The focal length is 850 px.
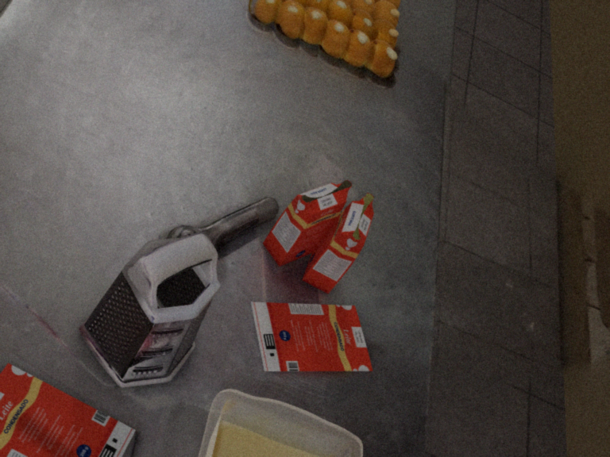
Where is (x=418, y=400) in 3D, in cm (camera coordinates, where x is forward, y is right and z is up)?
(116.3, 15.5, -23.6)

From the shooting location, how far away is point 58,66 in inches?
49.28

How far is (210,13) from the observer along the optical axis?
4.832ft

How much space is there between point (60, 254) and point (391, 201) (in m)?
0.55

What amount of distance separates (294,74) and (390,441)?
668 millimetres

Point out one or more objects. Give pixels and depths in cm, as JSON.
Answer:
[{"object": "metal lime squeezer", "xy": [218, 232], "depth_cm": 116.4}, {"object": "flattened red carton", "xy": [291, 336], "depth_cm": 113.3}, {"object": "box grater", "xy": [154, 354], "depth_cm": 96.3}]

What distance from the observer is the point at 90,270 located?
1069 millimetres

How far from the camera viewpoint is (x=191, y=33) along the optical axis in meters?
1.42

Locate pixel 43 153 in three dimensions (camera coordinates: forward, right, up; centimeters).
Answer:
(114.6, -35.4, 10.2)

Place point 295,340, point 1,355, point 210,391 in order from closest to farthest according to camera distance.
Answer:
1. point 1,355
2. point 210,391
3. point 295,340

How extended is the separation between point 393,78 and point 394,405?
0.68 metres

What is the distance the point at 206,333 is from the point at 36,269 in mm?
225

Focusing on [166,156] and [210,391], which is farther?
[166,156]

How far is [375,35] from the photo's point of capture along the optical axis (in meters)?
1.59

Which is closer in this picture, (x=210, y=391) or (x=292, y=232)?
(x=210, y=391)

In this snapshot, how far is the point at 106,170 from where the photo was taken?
3.852 ft

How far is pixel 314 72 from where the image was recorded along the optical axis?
4.907 feet

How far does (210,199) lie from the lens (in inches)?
48.10
